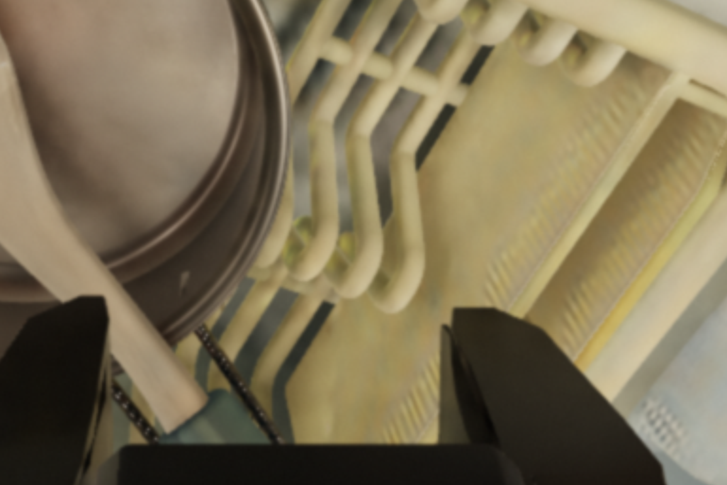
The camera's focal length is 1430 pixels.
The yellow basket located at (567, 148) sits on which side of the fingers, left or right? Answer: It's right for the yellow basket located at (567, 148).
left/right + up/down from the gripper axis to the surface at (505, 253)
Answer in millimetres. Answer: The gripper should go 40 millimetres to the right and 16 millimetres down.
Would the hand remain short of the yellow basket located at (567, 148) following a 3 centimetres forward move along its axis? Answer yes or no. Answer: Yes
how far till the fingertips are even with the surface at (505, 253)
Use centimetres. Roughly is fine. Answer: 6 centimetres along the approach axis.
